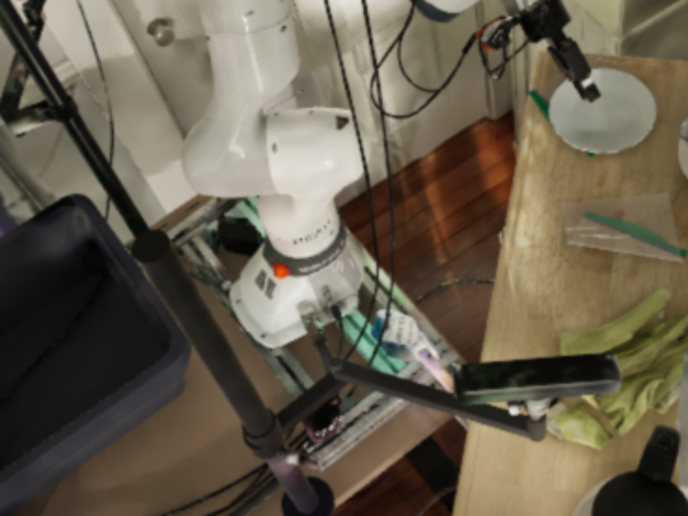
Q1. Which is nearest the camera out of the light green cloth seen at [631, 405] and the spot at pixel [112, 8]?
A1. the light green cloth seen at [631, 405]

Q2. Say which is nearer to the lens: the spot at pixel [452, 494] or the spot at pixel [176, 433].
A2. the spot at pixel [176, 433]

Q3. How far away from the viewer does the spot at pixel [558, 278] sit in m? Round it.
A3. around 1.6 m

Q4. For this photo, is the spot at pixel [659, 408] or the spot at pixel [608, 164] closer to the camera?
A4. the spot at pixel [659, 408]

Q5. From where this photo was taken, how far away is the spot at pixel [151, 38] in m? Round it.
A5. around 2.0 m

